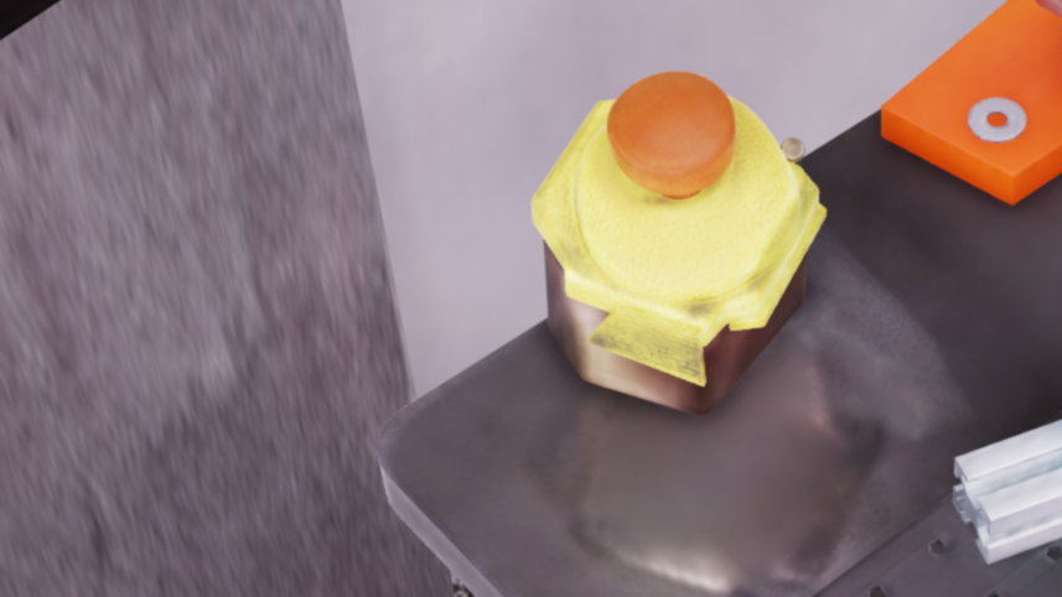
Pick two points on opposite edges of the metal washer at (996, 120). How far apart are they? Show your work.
Actual size ≈ 1.9 cm
Endpoints: (968, 120), (1025, 120)
Size in pixels = 1025 − 968 = 57 px
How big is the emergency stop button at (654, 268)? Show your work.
Actual size ≈ 10.4 cm
Endpoints: (581, 377), (758, 117)
Size in pixels = √((758 − 581)² + (377 − 117)²) = 315 px
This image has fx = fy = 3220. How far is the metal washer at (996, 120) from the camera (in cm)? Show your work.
Distance = focal length × actual size ÷ size in pixels = 3220 × 1.9 ÷ 57 = 107.3 cm
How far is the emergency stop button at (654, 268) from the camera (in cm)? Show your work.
Distance = focal length × actual size ÷ size in pixels = 3220 × 10.4 ÷ 315 = 106.3 cm
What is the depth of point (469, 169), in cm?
171.9
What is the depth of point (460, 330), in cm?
180.6
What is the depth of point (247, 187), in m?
1.25
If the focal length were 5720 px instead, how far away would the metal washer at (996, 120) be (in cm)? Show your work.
Distance = focal length × actual size ÷ size in pixels = 5720 × 1.9 ÷ 57 = 190.7 cm
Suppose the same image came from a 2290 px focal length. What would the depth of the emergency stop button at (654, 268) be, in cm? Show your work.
Distance = focal length × actual size ÷ size in pixels = 2290 × 10.4 ÷ 315 = 75.6 cm
